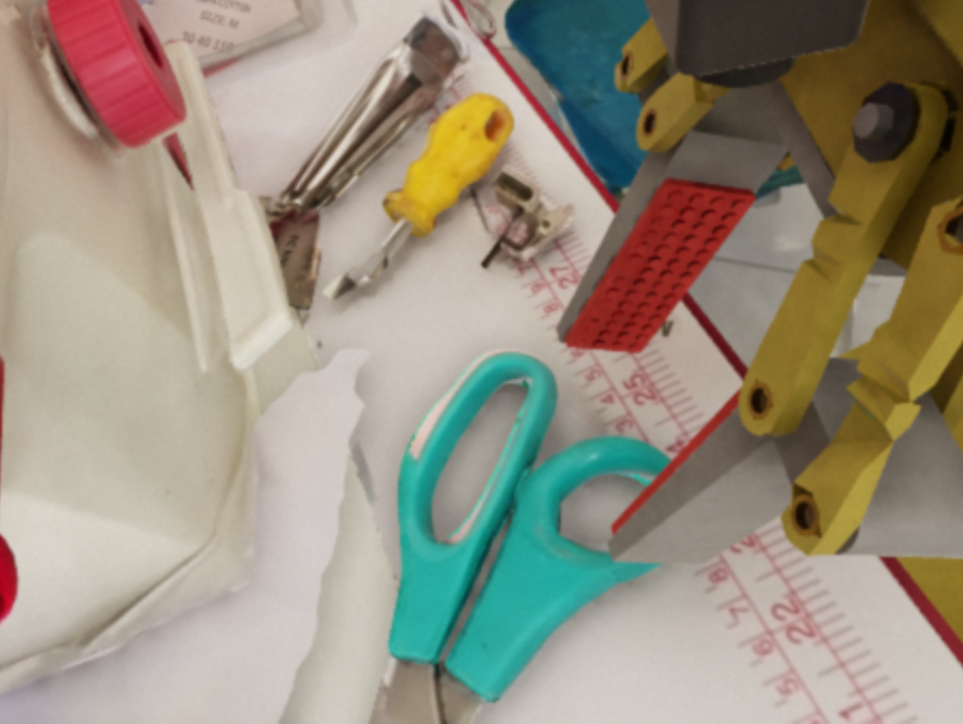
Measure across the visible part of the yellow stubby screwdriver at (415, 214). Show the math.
Actual size ~ 8.3 cm
Edge pixels: (371, 282), (494, 94)
Size in the image = sqrt((494 - 371)**2 + (282 - 94)**2) = 225 px
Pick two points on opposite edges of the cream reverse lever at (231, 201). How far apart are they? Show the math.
Actual size ~ 1.7 cm
Edge pixels: (199, 209), (256, 195)
Size in the image = sqrt((256 - 199)**2 + (209 - 195)**2) = 59 px
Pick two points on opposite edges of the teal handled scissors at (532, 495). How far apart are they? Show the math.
Actual size ~ 9.2 cm
Edge pixels: (508, 691), (548, 366)
Size in the image = sqrt((548 - 508)**2 + (691 - 366)**2) = 327 px
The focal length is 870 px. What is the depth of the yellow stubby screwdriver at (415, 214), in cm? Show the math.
Depth = focal length * actual size / size in the image = 870 * 8.3 / 225 = 32.1 cm
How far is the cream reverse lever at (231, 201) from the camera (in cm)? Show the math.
Depth = focal length * actual size / size in the image = 870 * 1.7 / 59 = 25.1 cm
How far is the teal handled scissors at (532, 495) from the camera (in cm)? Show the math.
Depth = focal length * actual size / size in the image = 870 * 9.2 / 327 = 24.5 cm
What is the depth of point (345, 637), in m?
0.24
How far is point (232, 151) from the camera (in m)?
0.38
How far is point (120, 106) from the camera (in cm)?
22.2
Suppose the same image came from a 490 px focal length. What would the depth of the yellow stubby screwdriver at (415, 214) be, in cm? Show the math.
Depth = focal length * actual size / size in the image = 490 * 8.3 / 225 = 18.1 cm
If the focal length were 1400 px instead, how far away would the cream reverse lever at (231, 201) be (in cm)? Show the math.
Depth = focal length * actual size / size in the image = 1400 * 1.7 / 59 = 40.3 cm
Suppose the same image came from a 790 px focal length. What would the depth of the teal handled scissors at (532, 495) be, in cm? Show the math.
Depth = focal length * actual size / size in the image = 790 * 9.2 / 327 = 22.2 cm
